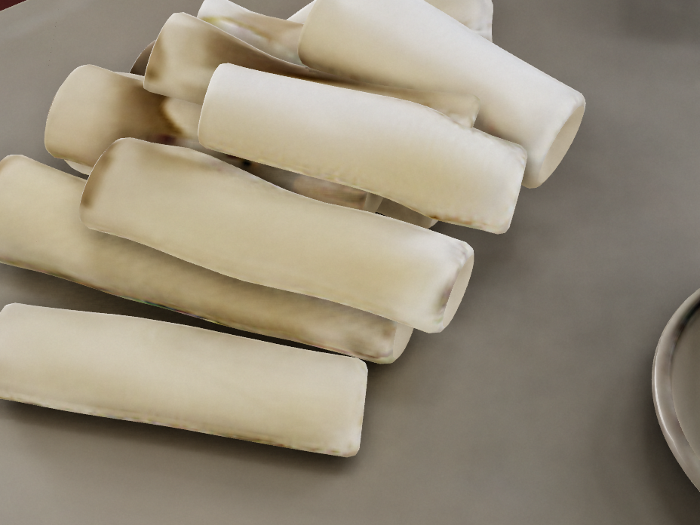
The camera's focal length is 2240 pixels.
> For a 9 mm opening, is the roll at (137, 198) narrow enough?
No
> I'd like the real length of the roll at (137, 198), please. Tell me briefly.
About 76 mm, I think.
